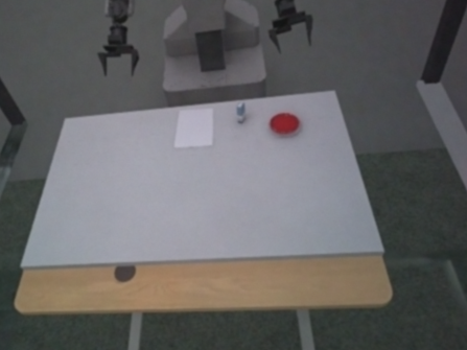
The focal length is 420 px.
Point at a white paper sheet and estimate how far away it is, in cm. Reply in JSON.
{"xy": [187, 130], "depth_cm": 118.3}
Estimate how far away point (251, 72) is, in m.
2.031
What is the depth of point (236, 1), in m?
2.157
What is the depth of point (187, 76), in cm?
209.7
